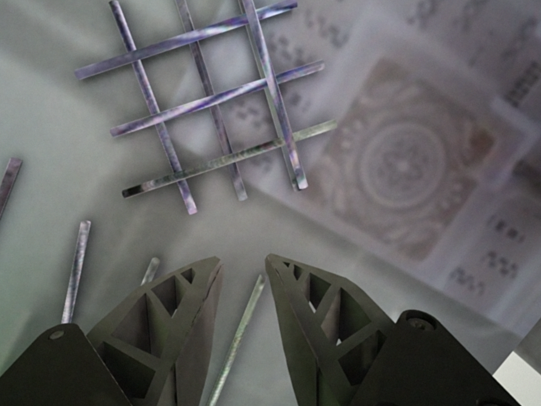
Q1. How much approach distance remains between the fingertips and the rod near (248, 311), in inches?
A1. 1.6 in along the approach axis.

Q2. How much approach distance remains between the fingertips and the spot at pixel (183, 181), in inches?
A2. 1.6 in along the approach axis.

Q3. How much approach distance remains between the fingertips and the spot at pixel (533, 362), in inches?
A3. 2.3 in along the approach axis.

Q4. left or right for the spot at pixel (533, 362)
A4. The answer is right.

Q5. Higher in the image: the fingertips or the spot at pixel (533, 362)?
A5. The fingertips are higher in the image.

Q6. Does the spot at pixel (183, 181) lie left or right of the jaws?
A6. left

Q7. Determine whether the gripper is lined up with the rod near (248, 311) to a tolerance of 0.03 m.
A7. nope

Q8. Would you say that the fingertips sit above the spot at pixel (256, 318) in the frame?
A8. Yep.

